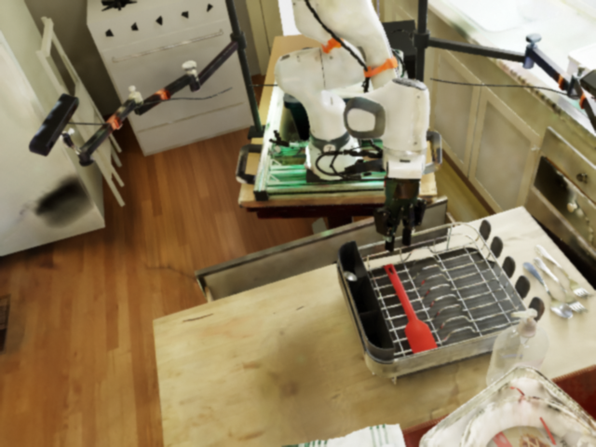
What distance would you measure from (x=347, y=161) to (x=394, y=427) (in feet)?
2.73

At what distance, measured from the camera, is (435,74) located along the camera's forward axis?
8.725 feet

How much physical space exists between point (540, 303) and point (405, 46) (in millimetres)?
1189

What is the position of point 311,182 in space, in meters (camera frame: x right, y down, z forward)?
(0.042, -0.125, 1.614)

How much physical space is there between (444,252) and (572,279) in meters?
0.31

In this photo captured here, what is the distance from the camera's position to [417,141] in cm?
103.2

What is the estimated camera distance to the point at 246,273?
5.121ft

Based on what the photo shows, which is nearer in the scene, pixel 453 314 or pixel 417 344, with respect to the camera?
pixel 417 344

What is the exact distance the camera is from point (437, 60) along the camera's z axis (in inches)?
102.03

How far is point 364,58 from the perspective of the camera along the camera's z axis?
3.767ft

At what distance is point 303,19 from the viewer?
1266mm

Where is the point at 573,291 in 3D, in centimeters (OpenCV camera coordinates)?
(66.3, 16.5, 126.5)

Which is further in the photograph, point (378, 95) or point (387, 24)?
point (387, 24)

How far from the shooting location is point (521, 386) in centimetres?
91.0

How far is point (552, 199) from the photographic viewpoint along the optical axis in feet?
6.45

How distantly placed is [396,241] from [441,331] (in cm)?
24.3

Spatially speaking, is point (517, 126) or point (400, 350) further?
point (517, 126)
